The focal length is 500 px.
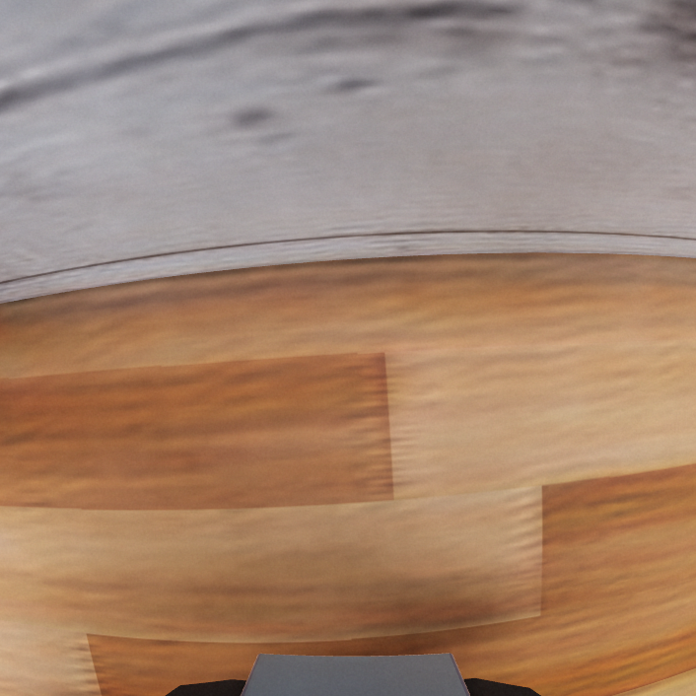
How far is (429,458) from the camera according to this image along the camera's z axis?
0.322ft

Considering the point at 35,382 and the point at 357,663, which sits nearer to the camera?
the point at 357,663

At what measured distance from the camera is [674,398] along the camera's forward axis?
0.100 metres

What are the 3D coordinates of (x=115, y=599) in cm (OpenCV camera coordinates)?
(-5.2, 5.5, 9.4)

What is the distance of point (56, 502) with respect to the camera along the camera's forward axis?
9.6 centimetres

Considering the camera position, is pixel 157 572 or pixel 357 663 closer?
pixel 357 663

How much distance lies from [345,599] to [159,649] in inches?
1.77

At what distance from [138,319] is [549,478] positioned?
9.4cm

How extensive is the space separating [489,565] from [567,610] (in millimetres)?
24

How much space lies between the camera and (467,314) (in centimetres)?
10.1

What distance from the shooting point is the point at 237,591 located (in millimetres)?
95

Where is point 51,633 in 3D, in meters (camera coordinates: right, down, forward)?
(-0.072, 0.067, 0.093)

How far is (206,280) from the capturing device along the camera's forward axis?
102 mm

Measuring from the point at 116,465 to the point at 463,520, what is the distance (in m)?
0.074

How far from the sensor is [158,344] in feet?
0.329

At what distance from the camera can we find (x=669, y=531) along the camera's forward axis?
96 millimetres

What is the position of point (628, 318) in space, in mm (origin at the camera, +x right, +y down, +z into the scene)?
(63, -8, 102)

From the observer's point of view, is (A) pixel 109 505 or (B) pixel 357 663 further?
(A) pixel 109 505

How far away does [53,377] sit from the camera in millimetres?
99

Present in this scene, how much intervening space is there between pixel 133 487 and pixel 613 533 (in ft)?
0.348
